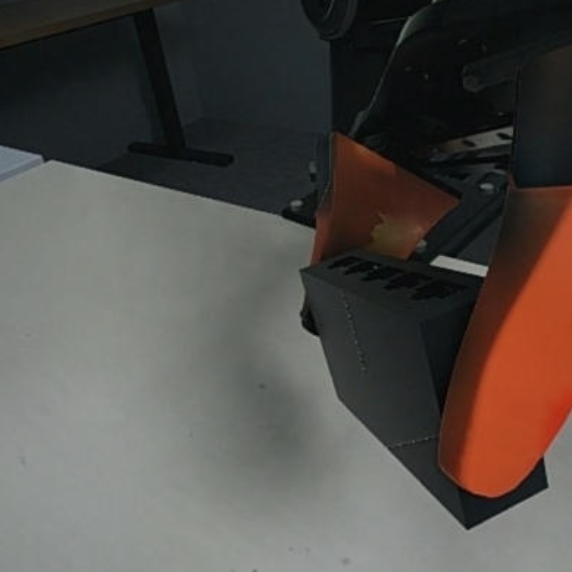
- Where along the depth axis is pixel x=236, y=331, counting from the camera?
1) 599 mm
2) 1275 mm
3) 281 mm
- 3) 281 mm
- In three-dimensional space, how far apart are pixel x=63, y=460 and the black network box @ x=360, y=294?
1) 170 mm
2) 279 mm
3) 751 mm
4) 458 mm
- 1) 170 mm
- What's the straight distance from pixel x=312, y=531 over to pixel x=141, y=346?
1) 643 mm
2) 146 mm
3) 69 mm
4) 306 mm
- 2) 146 mm
- What's the depth to the black network box @ x=360, y=294?
1) 124 mm
2) 60 mm
- 1) 124 mm
- Depth of pixel x=312, y=531 from the viewer?
1) 313 mm
2) 104 mm
3) 180 mm
- 3) 180 mm
- Is pixel x=63, y=460 or is pixel x=143, y=356 the farther one from the camera?
1) pixel x=143, y=356
2) pixel x=63, y=460
- 1) pixel x=143, y=356
